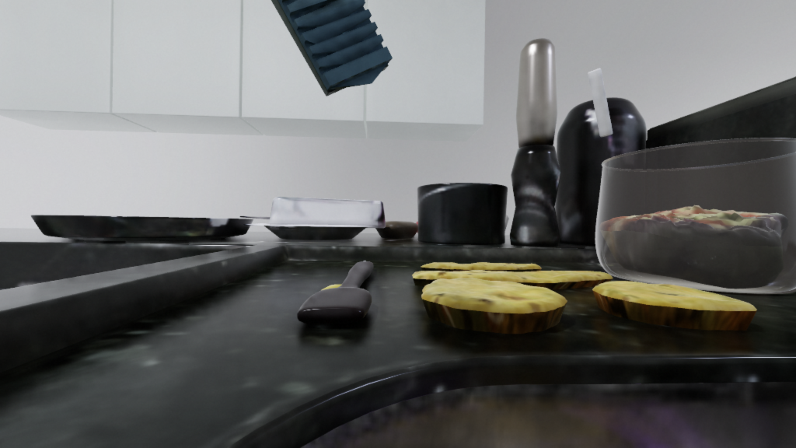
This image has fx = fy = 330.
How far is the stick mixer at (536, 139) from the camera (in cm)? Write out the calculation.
Actual size ≈ 30.6 cm
Edge pixels: (535, 246), (537, 39)
Size in the image = √((537 - 535)² + (246 - 39)²) = 207 px
Distance = focal length · actual size / size in the image = 330 · 30.6 / 207 = 48.8 cm
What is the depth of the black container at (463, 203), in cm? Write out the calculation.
Actual size ≈ 14.2 cm
Edge pixels: (417, 213), (506, 213)
Size in the image = 506 - 417 = 89 px
Distance = focal length · actual size / size in the image = 330 · 14.2 / 89 = 52.7 cm
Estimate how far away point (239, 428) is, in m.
0.08
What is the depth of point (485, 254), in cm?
45.6
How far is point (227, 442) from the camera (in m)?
0.07
